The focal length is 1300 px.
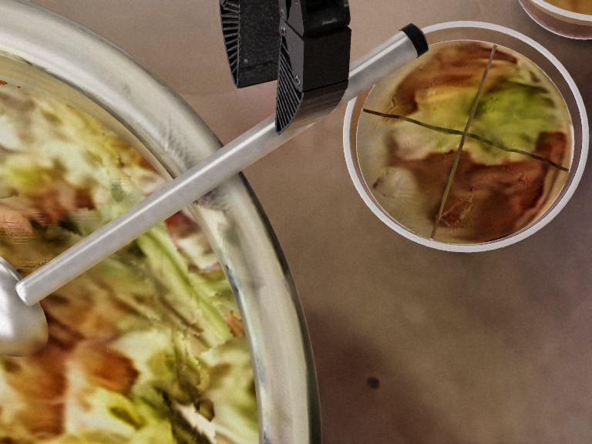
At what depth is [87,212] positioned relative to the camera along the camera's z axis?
0.754m

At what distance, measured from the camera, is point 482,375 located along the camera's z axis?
32.44 inches

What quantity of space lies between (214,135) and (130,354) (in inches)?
5.14

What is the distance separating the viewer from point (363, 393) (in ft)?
2.715

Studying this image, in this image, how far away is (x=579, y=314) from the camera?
82.9 cm

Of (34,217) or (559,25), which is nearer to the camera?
(34,217)

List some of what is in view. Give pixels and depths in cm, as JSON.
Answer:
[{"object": "food portion", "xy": [491, 178], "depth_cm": 77.6}, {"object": "filled clear container", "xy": [543, 63], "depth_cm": 79.1}, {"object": "steel ladle", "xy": [28, 292], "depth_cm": 67.7}]

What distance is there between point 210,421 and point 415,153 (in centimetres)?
21.1

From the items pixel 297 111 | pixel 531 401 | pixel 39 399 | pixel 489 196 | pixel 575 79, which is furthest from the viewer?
pixel 575 79

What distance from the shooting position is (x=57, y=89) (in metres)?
0.752

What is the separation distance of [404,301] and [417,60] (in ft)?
0.512

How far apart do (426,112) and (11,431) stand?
308mm

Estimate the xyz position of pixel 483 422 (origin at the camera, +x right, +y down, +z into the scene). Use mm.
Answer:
(118, 126, 816)

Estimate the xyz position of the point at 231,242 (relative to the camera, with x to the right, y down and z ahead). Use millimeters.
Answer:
(-35, 11, 696)

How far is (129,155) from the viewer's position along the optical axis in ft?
2.464

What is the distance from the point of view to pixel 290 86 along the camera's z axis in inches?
25.43

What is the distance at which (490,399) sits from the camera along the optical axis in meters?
0.820

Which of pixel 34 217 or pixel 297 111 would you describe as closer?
pixel 297 111
